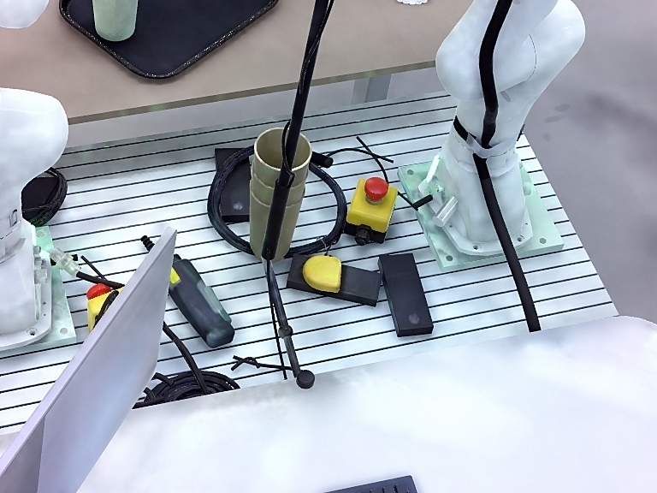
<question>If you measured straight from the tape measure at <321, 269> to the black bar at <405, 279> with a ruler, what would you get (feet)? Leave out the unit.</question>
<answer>0.5</answer>
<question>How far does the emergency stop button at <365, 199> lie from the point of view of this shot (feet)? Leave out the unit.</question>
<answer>7.5</answer>
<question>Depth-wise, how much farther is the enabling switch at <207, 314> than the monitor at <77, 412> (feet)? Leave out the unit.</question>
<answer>1.7</answer>
